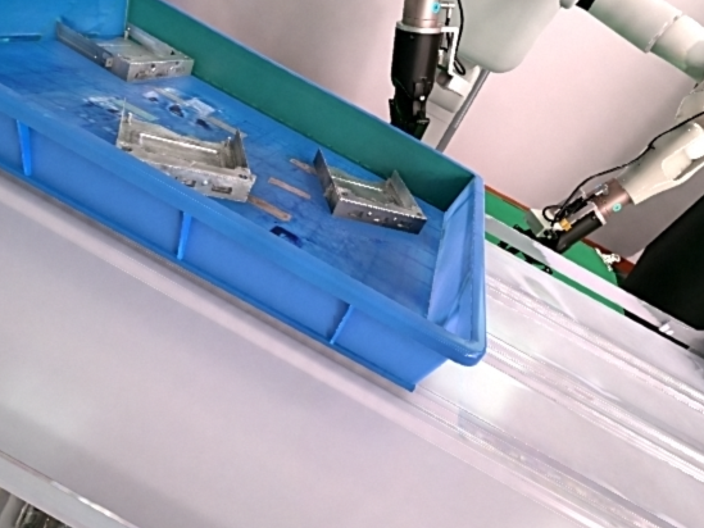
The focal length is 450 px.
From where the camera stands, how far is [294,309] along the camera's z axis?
33.2 centimetres

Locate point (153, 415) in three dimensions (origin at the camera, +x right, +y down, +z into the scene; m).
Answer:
(-0.105, 0.078, 0.261)

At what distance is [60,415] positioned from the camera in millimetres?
242

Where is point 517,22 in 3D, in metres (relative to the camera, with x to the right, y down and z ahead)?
(0.387, -0.565, 0.960)

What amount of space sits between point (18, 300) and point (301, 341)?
0.567 ft

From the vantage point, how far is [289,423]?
29.1cm

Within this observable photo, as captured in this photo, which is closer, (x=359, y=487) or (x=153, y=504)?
(x=153, y=504)

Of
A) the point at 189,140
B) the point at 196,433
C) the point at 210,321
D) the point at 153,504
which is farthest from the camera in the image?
the point at 189,140

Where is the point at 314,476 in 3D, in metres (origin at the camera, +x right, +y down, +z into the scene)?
(-0.019, 0.116, 0.274)

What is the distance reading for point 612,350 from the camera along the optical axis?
20.95 inches

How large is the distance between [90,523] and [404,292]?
0.28 m

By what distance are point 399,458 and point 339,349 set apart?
0.08 metres

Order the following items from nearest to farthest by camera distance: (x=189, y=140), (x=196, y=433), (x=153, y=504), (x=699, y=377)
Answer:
(x=153, y=504) < (x=196, y=433) < (x=189, y=140) < (x=699, y=377)

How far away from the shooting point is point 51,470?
22.5cm

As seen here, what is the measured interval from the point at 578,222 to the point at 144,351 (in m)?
0.77

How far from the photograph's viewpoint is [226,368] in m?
0.30

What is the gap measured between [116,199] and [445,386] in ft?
0.93

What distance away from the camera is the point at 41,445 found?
230 mm

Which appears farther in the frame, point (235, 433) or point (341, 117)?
point (341, 117)

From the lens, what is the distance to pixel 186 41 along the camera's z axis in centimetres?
59.2

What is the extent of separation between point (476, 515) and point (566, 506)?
0.08 meters

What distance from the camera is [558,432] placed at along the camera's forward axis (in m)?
0.39

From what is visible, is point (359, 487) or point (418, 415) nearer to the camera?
point (359, 487)
